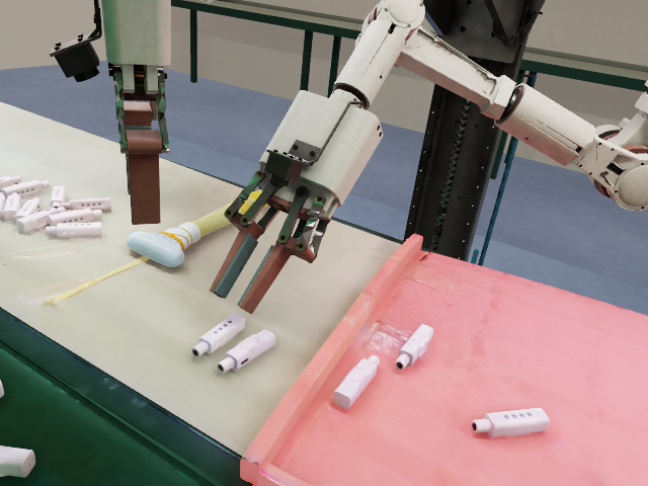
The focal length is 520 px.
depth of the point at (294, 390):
0.370 m.
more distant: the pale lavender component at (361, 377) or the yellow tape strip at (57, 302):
The yellow tape strip.
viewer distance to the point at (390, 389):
0.405 m.
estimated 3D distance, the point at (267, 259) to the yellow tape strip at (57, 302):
0.201 m.
